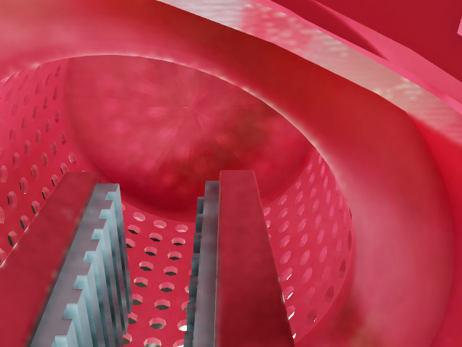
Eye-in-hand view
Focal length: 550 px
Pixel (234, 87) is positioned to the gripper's right.
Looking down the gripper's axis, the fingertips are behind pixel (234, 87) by 4 cm.
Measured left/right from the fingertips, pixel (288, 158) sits 2 cm right.
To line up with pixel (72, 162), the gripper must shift left.
